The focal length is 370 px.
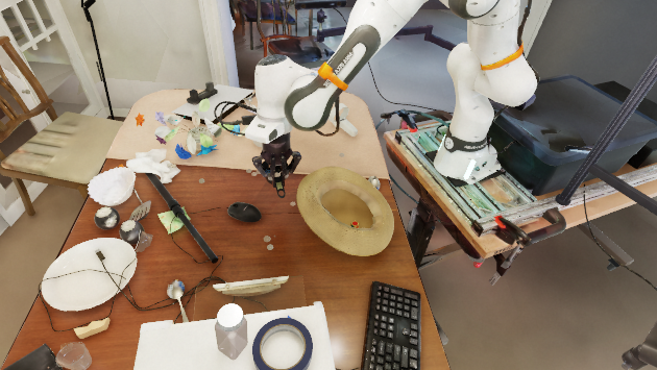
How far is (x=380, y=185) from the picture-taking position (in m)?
1.30

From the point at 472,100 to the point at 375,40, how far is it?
0.46 m

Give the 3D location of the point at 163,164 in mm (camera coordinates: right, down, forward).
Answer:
(-586, -74, 1301)

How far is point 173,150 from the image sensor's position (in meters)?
1.38

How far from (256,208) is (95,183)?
526 mm

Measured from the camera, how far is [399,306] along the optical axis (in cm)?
95.2

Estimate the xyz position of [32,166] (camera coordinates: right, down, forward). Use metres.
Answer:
(-1.417, -0.090, 1.757)

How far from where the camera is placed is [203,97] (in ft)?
5.19

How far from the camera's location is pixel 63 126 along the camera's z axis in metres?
1.99

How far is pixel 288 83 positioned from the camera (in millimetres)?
848

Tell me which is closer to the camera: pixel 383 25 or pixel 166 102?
pixel 383 25

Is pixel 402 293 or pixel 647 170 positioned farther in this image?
pixel 647 170

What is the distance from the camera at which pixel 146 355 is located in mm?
653

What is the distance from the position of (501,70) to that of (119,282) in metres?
1.12

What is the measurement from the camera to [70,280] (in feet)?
3.17

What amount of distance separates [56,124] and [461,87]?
6.847ft

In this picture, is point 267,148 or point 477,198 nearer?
point 267,148
